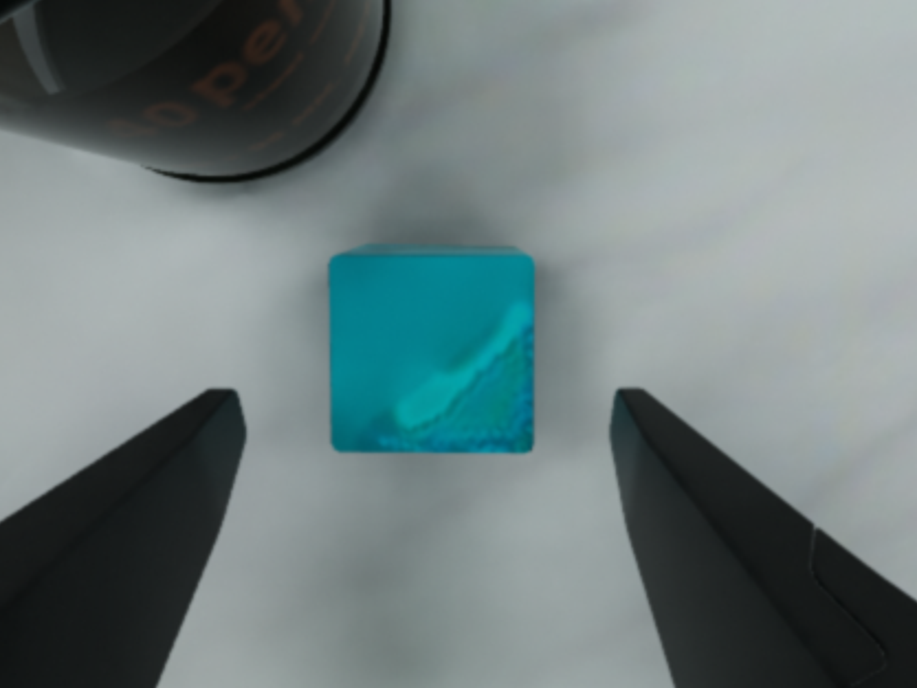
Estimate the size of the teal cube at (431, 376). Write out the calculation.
Actual size ≈ 4.3 cm
Endpoints: (431, 243), (431, 452)
Size in pixels = 452 - 243 = 209 px
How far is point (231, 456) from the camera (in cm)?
9.0
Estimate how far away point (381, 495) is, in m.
0.149
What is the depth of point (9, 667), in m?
0.052
